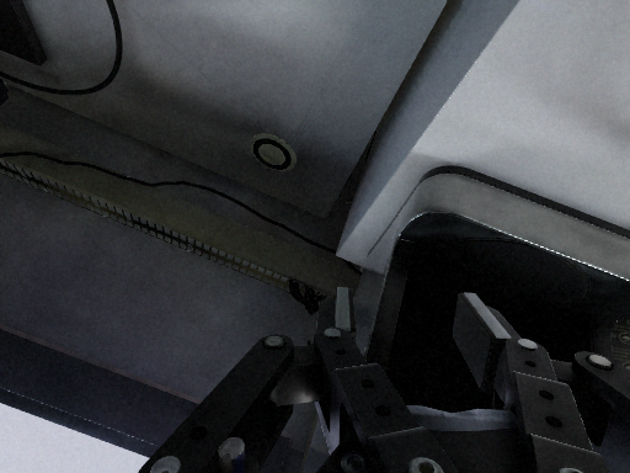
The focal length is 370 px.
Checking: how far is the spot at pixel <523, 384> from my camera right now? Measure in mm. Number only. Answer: 91
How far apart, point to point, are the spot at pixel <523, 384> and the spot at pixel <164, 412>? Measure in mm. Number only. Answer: 511
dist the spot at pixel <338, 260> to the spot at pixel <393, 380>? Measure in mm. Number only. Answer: 331
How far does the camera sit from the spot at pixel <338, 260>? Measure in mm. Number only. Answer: 671
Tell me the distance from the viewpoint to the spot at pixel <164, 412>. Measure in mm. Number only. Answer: 492
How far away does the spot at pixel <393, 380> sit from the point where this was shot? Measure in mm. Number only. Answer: 355
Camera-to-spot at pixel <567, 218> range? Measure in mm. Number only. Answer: 290
